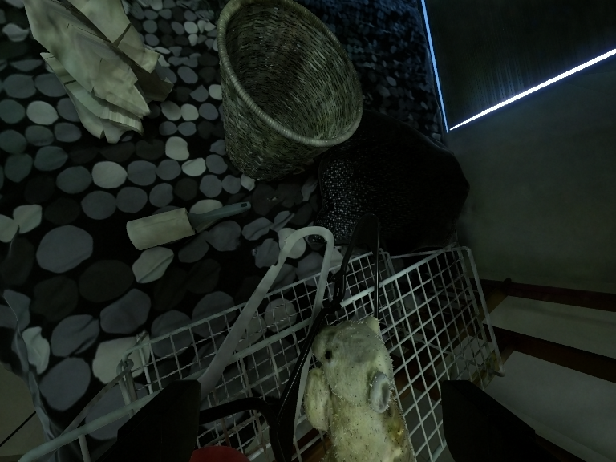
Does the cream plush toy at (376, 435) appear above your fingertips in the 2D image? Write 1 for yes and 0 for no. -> 0.
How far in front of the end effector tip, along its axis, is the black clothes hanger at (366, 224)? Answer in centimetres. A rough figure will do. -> 18 cm more.
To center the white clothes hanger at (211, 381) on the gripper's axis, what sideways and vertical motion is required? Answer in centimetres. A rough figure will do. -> The alignment correction needed for the white clothes hanger at (211, 381) in the tool frame is 7 cm left and 4 cm down.
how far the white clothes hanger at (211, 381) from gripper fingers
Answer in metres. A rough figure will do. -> Distance is 0.11 m.
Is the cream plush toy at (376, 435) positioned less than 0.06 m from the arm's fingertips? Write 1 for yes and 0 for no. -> 0
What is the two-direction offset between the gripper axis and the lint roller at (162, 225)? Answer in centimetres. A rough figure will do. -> To center the lint roller at (162, 225) on the tool axis, the gripper moves 29 cm left and 10 cm up.
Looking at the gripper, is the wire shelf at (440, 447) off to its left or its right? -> Hmm, right.
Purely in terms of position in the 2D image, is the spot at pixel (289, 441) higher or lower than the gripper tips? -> The spot at pixel (289, 441) is lower in the 2D image.
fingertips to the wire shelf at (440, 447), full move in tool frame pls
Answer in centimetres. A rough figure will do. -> Move the gripper 18 cm right, 22 cm down and 23 cm forward.
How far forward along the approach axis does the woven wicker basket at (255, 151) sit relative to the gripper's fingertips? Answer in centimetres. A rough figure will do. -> 31 cm forward.
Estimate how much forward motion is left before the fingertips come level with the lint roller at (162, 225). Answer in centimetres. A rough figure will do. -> Looks like 31 cm.
